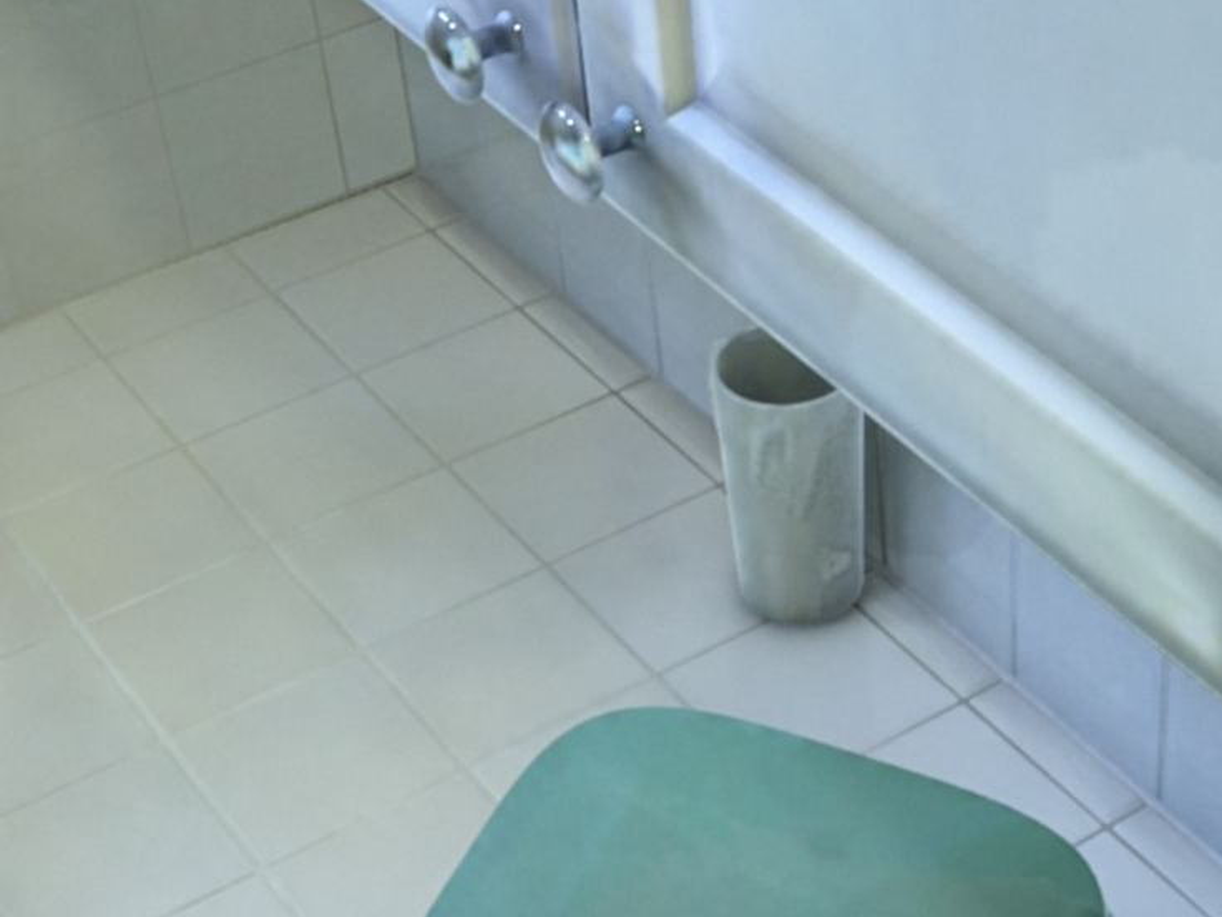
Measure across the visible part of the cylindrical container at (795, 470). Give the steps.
Real span ~ 7.1 cm
Opposite edges: (725, 482), (863, 460)
Span in pixels = sqrt((863 - 725)**2 + (482 - 460)**2) = 140 px
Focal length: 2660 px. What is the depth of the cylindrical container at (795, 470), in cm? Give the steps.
Depth = focal length * real span / span in pixels = 2660 * 7.1 / 140 = 134.9 cm
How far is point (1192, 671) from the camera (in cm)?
63.3
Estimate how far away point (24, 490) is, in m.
1.510
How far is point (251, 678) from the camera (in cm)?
137.8
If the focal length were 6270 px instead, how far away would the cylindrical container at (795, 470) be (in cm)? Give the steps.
Depth = focal length * real span / span in pixels = 6270 * 7.1 / 140 = 318.0 cm
